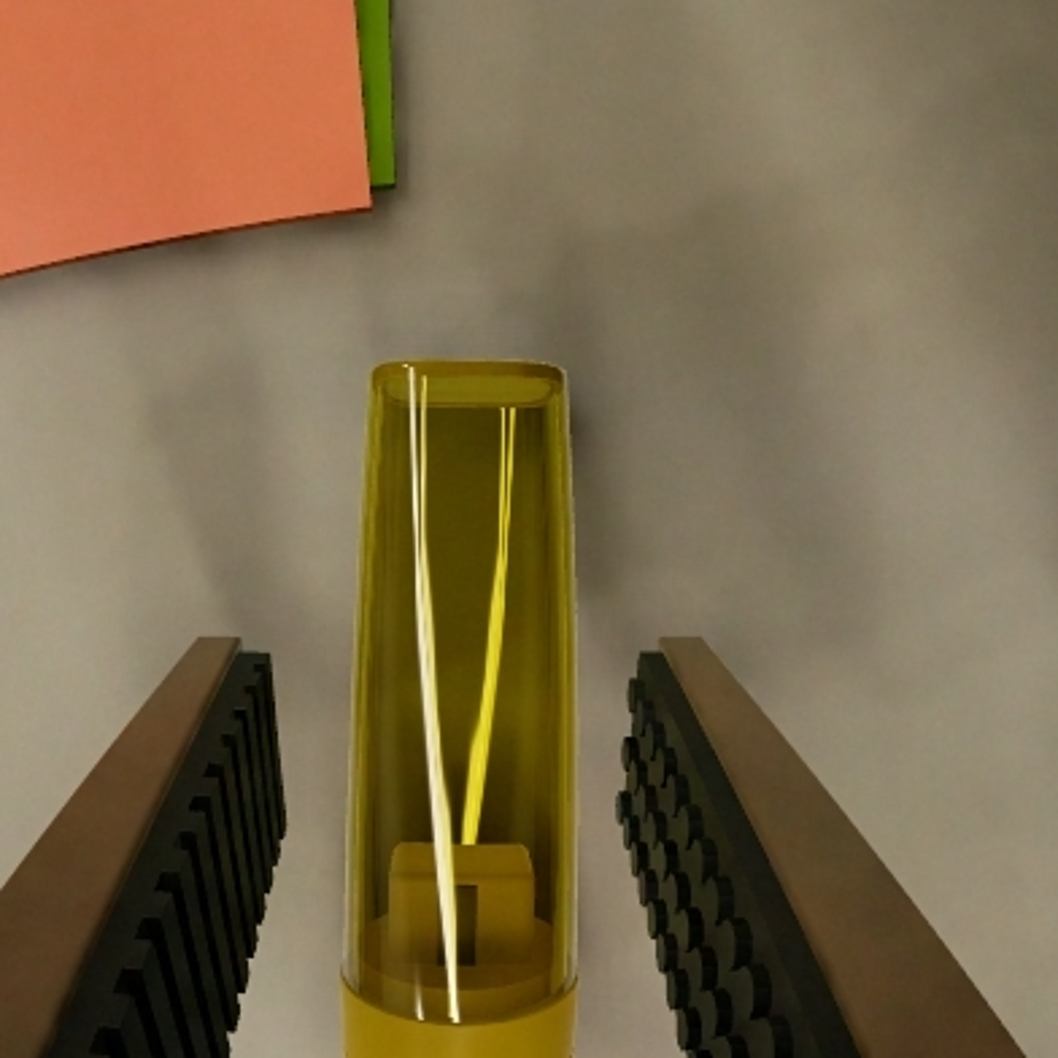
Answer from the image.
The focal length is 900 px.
<question>Can you estimate how long the yellow translucent container at <492, 611> is?
Options: 0.063 m | 0.098 m</question>
<answer>0.063 m</answer>
<question>Please report the distance between the lens and the yellow translucent container at <492, 611>.
Options: 0.047 m | 0.080 m</question>
<answer>0.080 m</answer>
<question>Estimate the yellow translucent container at <492, 611>'s real width, not how big it looks in the image.
Options: 0.010 m | 0.021 m</question>
<answer>0.021 m</answer>
